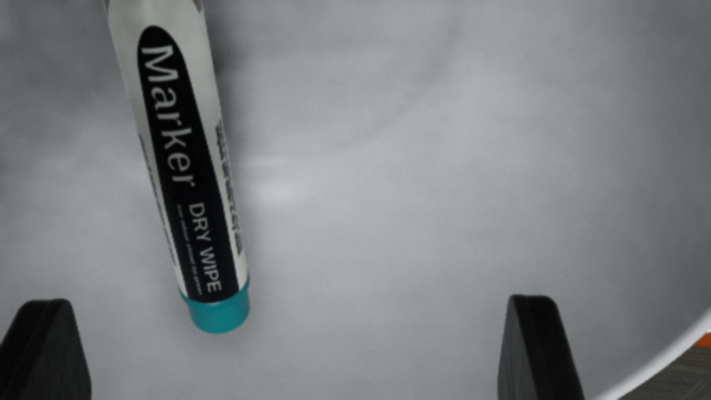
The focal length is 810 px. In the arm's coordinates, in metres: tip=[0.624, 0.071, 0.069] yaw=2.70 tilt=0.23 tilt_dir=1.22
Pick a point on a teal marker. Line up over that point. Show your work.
Teal marker: at (199, 245)
Going straight down, the gripper lands at: (303, 51)
Gap right in the image ≈ -0.022 m
Gap up in the image ≈ -0.021 m
Image right, in the arm's axes = (cos(yaw), sin(yaw)) = (cos(2.70), sin(2.70)) = (-0.904, 0.427)
Image up, in the arm's axes = (-sin(yaw), cos(yaw)) = (-0.427, -0.904)
Move = gap right * image right + gap up * image up = -0.022 * (-0.904, 0.427) + (-0.021) * (-0.427, -0.904) = (0.029, 0.010) m
Target = tip + move = (0.624, 0.071) + (0.029, 0.010) = (0.653, 0.081) m
Length of the move = sqrt(0.029^2 + 0.010^2) = 0.031 m
Lined up before the move (within 0.02 m)? 0.031 >= 0.02, so no
